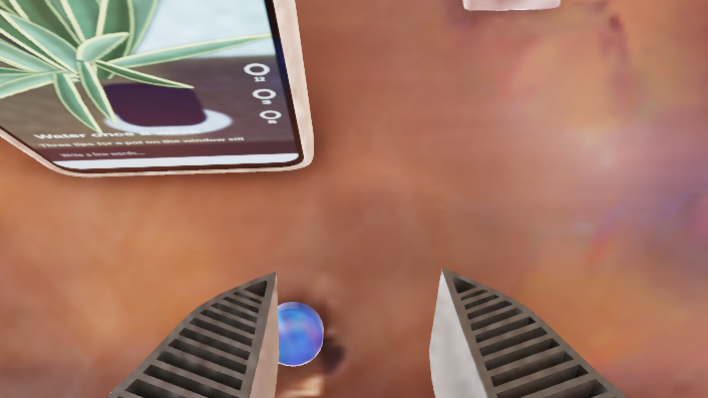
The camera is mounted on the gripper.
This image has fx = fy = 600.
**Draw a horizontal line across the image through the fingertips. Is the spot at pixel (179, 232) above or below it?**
above

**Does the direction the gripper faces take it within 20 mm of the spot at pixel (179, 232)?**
no

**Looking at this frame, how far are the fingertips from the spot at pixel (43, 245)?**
118 mm

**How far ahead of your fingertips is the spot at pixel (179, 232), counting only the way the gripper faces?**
62 mm

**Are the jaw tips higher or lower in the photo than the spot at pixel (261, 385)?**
higher

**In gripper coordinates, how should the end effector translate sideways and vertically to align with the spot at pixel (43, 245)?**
left by 99 mm / down by 22 mm

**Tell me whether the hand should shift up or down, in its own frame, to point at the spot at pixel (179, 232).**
down

